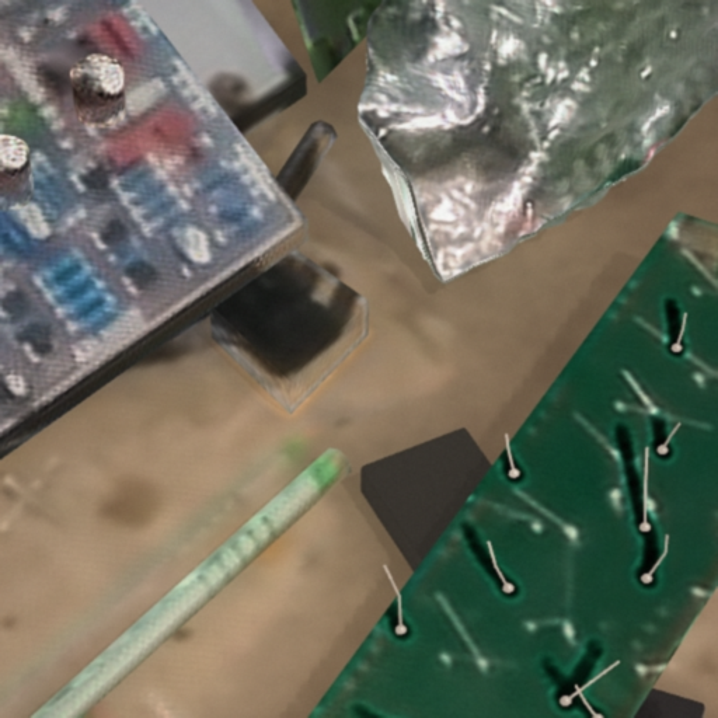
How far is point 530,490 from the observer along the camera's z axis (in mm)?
509

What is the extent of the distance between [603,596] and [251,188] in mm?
120

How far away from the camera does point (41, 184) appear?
1.800ft

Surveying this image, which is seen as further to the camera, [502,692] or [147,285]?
[147,285]

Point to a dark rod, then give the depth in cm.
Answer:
[293,173], 58.6 cm

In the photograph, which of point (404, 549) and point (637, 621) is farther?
point (404, 549)

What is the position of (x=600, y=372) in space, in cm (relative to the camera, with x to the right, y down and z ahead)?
(4.9, 0.3, 52.8)

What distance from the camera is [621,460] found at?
51.1cm

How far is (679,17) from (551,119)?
0.043 meters

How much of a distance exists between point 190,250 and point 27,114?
55 mm

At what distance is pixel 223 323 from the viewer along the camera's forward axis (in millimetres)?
553

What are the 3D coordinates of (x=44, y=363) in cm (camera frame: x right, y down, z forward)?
(-6.1, 0.1, 51.4)

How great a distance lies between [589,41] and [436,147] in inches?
1.61

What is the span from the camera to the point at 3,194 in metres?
0.538

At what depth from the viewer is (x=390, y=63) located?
562 mm

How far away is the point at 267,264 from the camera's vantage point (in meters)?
0.539

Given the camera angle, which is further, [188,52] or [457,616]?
[188,52]

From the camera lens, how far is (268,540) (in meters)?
0.520
